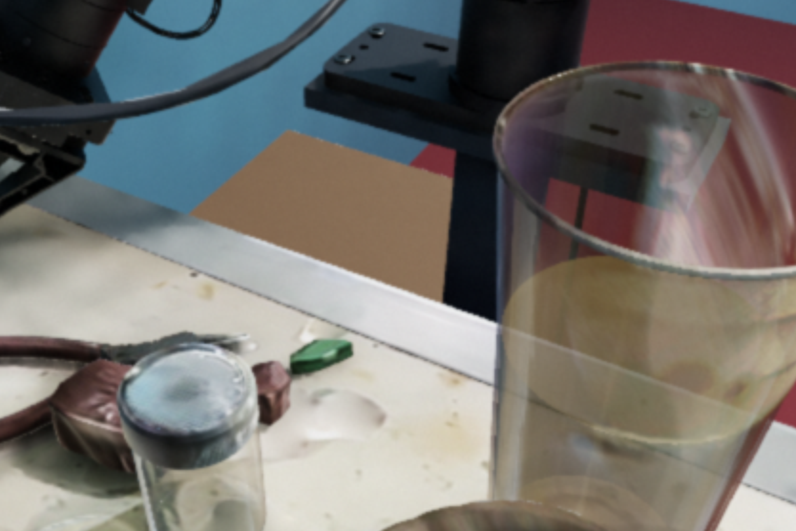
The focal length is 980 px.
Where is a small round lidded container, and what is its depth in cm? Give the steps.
Location: (220, 518)
Edges: (147, 513), (263, 489)
Span in the image = sqrt((263 - 147)^2 + (513 - 489)^2) = 118 px
Actual span: about 3.8 cm
Distance = focal length * actual span / span in the image = 980 * 3.8 / 118 = 31.6 cm
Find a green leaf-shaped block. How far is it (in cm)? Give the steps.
Location: (315, 352)
Edges: (290, 366), (350, 341)
Span in the image = sqrt((350 - 290)^2 + (366 - 341)^2) = 65 px
Actual span: about 2.7 cm
Distance = focal length * actual span / span in the image = 980 * 2.7 / 65 = 40.7 cm
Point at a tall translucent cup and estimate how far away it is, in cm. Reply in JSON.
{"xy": [649, 249], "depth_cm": 28.2}
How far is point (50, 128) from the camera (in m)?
0.398
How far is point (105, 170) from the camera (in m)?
1.265
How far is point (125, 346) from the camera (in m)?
0.392
